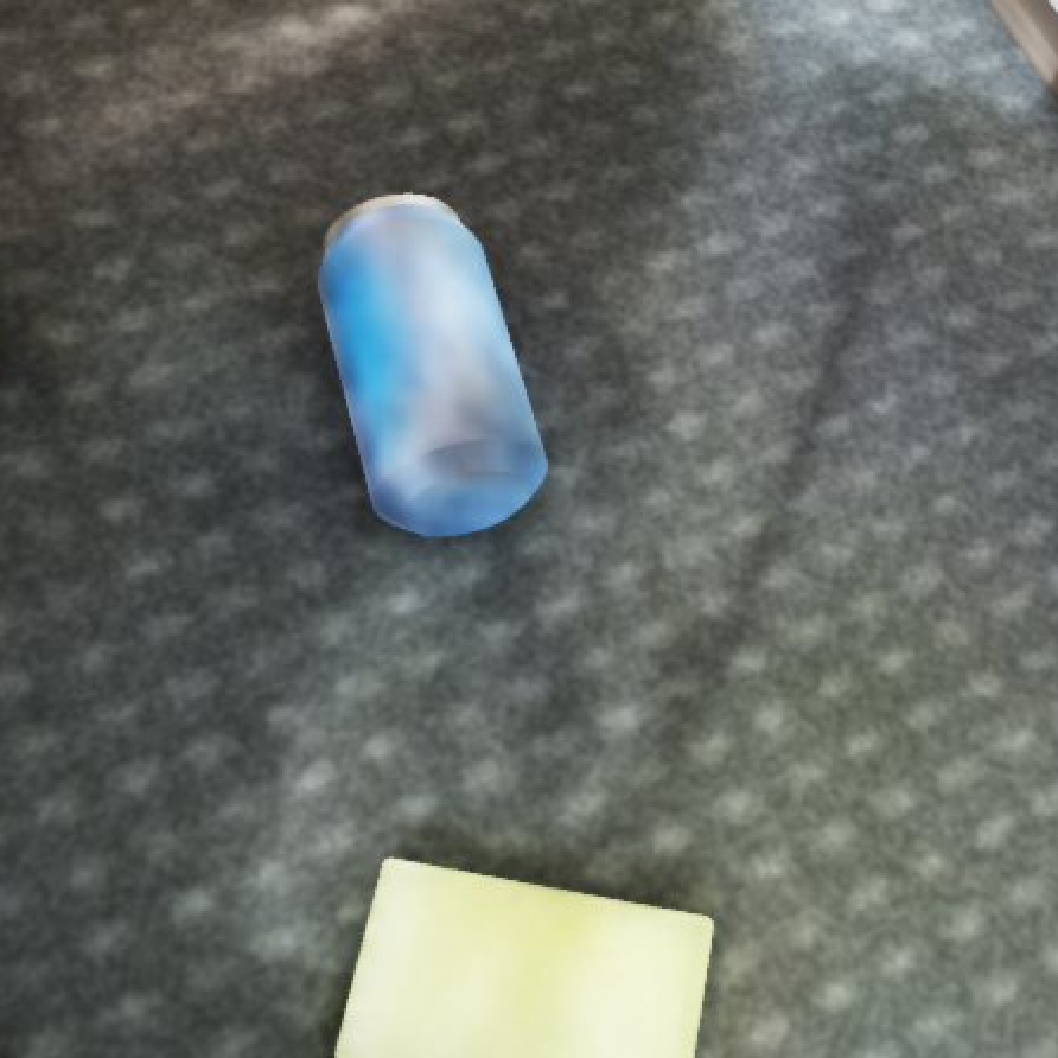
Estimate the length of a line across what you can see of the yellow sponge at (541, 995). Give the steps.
True span: about 11.3 cm
Endpoints: (358, 962), (699, 1024)
Span in the image = sqrt((699 - 358)^2 + (1024 - 962)^2) = 347 px
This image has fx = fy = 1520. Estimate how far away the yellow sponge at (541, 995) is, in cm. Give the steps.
Depth = focal length * true span / span in the image = 1520 * 11.3 / 347 = 49.5 cm
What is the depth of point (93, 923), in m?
0.511
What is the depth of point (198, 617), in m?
0.561
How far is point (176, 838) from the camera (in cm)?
52.6
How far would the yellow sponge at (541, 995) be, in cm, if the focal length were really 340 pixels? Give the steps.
Depth = focal length * true span / span in the image = 340 * 11.3 / 347 = 11.1 cm
